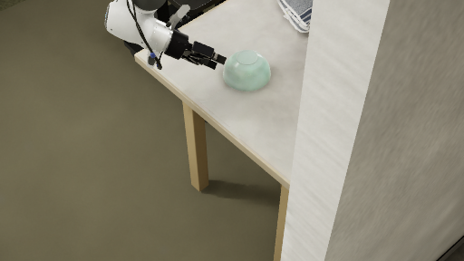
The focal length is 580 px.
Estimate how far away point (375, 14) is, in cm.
65.7
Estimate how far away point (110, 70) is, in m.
2.904
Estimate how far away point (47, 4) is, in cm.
323.8
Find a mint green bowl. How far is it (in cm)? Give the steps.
Location: (241, 72)
Opposite edges: (224, 70), (269, 70)
Apparent size = 269 − 224 = 45 px
Actual size ≈ 14.1 cm
Depth = focal length × actual size ÷ apparent size = 580 × 14.1 ÷ 45 = 181.7 cm
